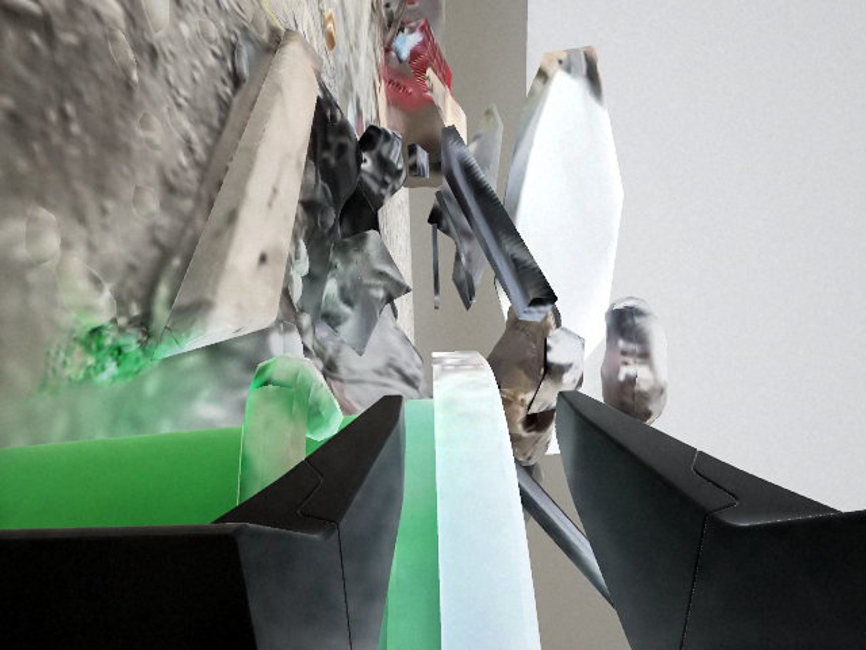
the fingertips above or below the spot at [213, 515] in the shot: above
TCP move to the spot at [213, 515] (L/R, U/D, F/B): left: 7.0 centimeters; down: 4.0 centimeters; forward: 1.7 centimeters
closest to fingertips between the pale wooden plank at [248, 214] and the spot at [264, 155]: the pale wooden plank at [248, 214]
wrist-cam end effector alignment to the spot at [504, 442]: right: 0.8 centimeters; down: 1.5 centimeters
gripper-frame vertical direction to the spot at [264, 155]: up
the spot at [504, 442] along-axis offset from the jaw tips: 1.3 centimeters
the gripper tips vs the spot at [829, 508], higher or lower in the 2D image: higher
